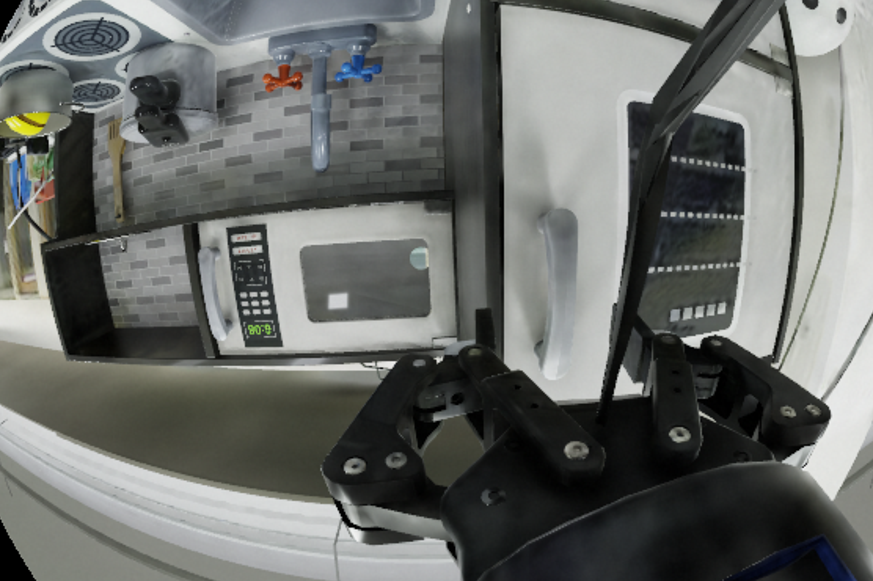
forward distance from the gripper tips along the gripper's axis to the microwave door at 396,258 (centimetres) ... 19.4
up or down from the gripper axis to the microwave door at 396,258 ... down
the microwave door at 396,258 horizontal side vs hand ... left
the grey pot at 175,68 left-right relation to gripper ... left
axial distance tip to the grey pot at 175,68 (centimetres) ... 15.5
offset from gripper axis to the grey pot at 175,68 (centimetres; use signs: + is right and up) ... (-36.0, 20.7)
